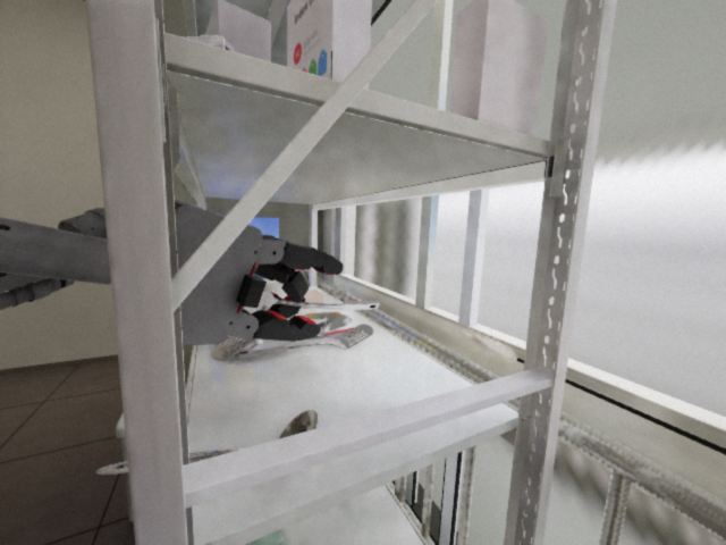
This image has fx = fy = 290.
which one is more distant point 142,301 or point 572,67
point 572,67
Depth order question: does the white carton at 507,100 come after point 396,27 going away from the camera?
yes
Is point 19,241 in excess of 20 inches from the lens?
no
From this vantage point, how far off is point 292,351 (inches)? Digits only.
26.8
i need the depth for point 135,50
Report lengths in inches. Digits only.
6.2
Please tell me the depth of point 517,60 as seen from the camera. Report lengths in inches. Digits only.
14.0
